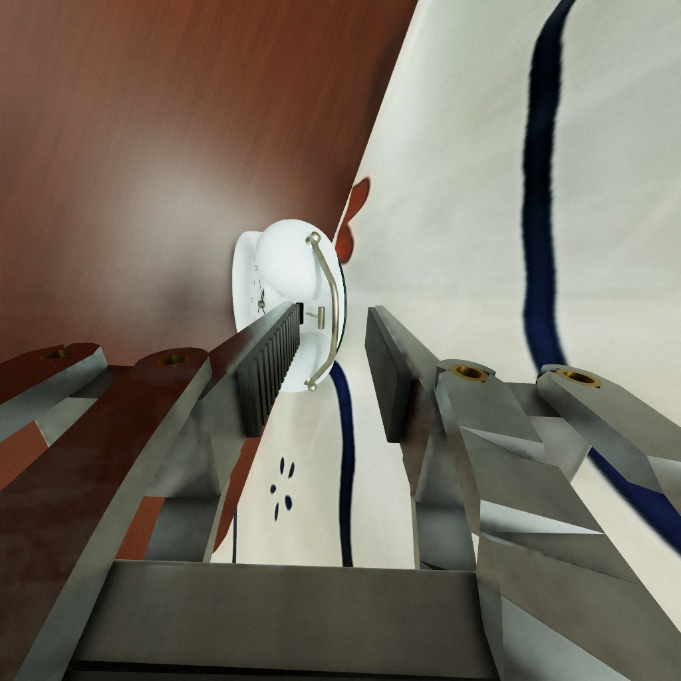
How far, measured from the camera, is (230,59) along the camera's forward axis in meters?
0.187

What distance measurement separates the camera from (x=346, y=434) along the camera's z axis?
0.498 ft

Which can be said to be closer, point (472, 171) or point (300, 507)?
point (472, 171)

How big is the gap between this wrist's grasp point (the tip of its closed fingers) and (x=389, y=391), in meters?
0.059

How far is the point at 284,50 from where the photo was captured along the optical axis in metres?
0.203

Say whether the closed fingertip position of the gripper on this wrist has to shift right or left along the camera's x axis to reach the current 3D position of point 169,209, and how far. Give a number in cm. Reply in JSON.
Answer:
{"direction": "left", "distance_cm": 13.5}

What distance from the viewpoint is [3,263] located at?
6.14 inches

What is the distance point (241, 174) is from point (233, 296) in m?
0.108

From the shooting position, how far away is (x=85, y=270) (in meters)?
0.176

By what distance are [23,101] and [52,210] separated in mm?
60

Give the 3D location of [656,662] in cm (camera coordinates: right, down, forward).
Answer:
(1.6, 1.7, 1.2)

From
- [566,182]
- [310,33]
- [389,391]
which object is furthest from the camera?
[310,33]

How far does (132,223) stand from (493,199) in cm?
25.0

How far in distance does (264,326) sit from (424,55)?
249 millimetres

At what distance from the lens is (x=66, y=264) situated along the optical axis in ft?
0.558

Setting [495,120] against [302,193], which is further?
[302,193]

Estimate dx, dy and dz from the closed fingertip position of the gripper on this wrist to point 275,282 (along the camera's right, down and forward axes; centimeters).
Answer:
(-3.1, -2.4, 1.3)

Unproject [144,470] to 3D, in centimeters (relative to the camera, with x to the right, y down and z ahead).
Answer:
(-1.9, 1.3, 2.3)

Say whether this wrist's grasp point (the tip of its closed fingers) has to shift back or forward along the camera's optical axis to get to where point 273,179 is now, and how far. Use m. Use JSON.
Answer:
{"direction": "forward", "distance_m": 0.110}

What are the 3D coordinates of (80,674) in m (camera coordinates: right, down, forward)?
(-0.015, 0.019, 0.014)

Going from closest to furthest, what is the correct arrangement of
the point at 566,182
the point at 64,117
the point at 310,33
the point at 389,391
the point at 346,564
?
1. the point at 389,391
2. the point at 566,182
3. the point at 346,564
4. the point at 64,117
5. the point at 310,33

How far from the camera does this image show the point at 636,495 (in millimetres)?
78

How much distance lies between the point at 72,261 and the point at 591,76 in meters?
0.311

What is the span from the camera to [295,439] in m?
0.201

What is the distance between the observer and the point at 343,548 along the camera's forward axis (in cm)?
13.3

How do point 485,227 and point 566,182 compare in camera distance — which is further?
point 485,227

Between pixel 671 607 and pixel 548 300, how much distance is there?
0.098 m
